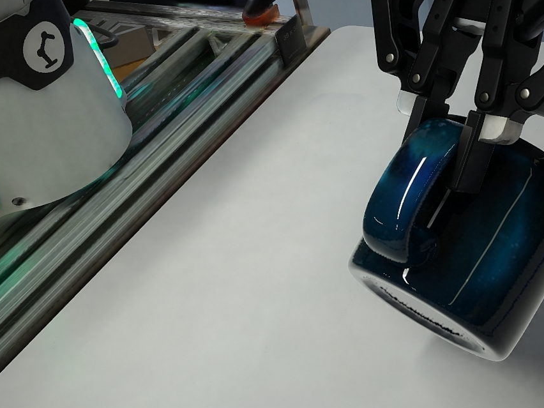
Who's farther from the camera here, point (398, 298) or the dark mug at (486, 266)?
point (398, 298)
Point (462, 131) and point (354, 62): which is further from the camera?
point (354, 62)
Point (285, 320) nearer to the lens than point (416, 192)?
No.
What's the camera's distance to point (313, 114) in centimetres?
74.3
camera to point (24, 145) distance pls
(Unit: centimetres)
62.9
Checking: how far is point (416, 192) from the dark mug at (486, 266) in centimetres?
5.4
